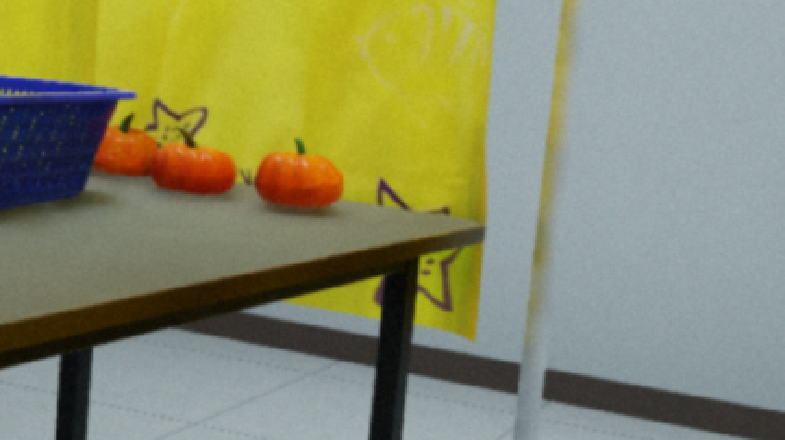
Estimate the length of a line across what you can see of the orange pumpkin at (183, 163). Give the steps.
Real size ≈ 7.8 cm
Edges: (158, 149), (228, 190)
Size in pixels = sqrt((228 - 158)^2 + (190 - 149)^2) = 81 px
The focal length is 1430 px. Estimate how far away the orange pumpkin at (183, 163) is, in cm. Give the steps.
Depth = focal length * real size / size in pixels = 1430 * 7.8 / 81 = 137.7 cm
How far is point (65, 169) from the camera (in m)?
1.248
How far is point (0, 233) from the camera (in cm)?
106.0
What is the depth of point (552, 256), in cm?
142.5
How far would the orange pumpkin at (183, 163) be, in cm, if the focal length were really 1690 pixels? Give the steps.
Depth = focal length * real size / size in pixels = 1690 * 7.8 / 81 = 162.7 cm
